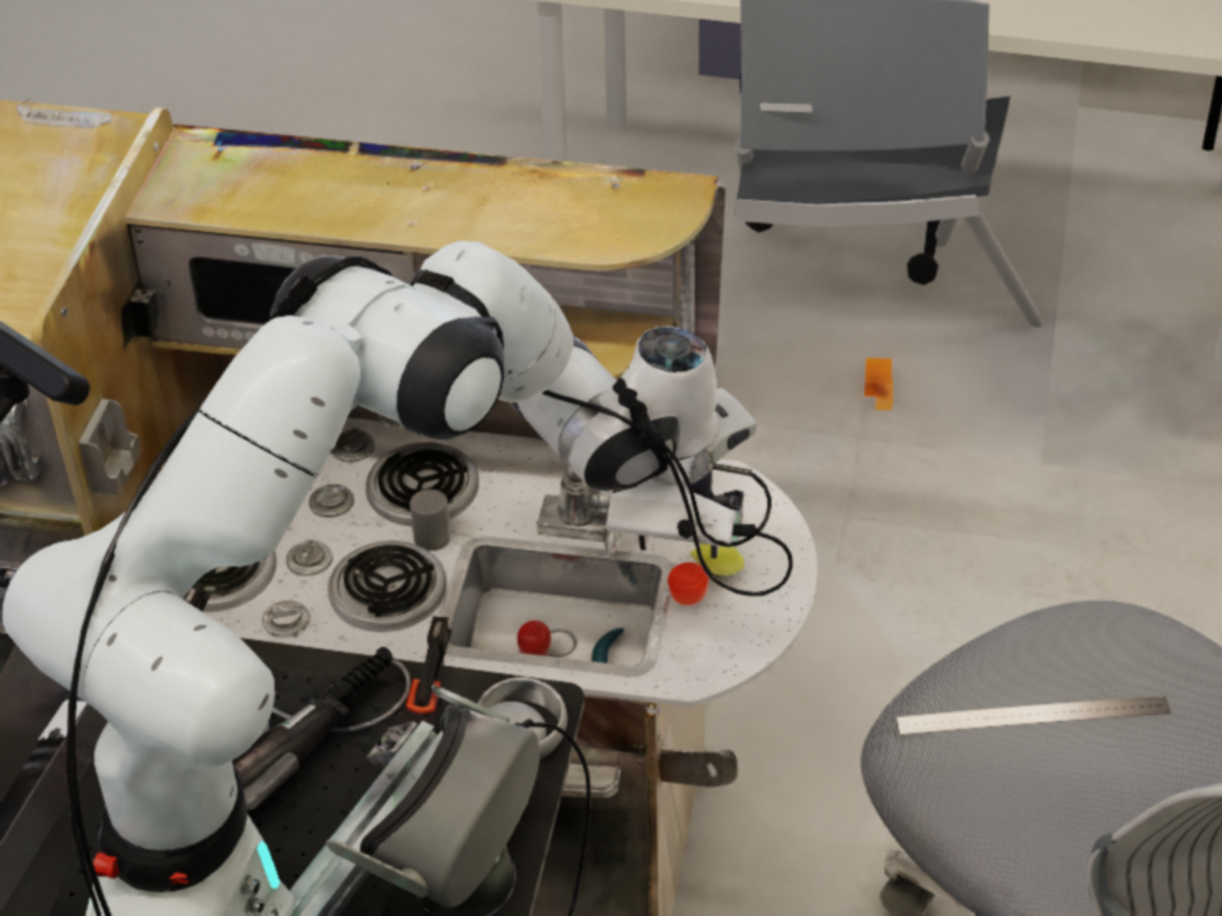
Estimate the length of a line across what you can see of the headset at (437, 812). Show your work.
True span ~ 18.6 cm
Opposite edges: (390, 882), (504, 715)
Apparent span = sqrt((504 - 390)**2 + (882 - 715)**2) = 202 px
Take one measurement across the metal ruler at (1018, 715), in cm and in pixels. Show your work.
True span ~ 31.2 cm
Opposite edges: (898, 725), (1168, 704)
Apparent span = sqrt((1168 - 898)**2 + (725 - 704)**2) = 271 px
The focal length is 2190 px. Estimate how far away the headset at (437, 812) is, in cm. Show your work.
Distance = focal length * true span / apparent span = 2190 * 18.6 / 202 = 201.7 cm
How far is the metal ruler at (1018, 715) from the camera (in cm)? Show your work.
Distance = focal length * true span / apparent span = 2190 * 31.2 / 271 = 252.1 cm
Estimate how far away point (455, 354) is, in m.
1.80
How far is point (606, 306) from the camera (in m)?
2.52
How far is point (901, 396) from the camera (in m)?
3.60
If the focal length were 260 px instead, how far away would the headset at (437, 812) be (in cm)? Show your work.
Distance = focal length * true span / apparent span = 260 * 18.6 / 202 = 23.9 cm
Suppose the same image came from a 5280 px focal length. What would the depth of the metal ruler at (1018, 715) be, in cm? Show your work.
Distance = focal length * true span / apparent span = 5280 * 31.2 / 271 = 607.9 cm
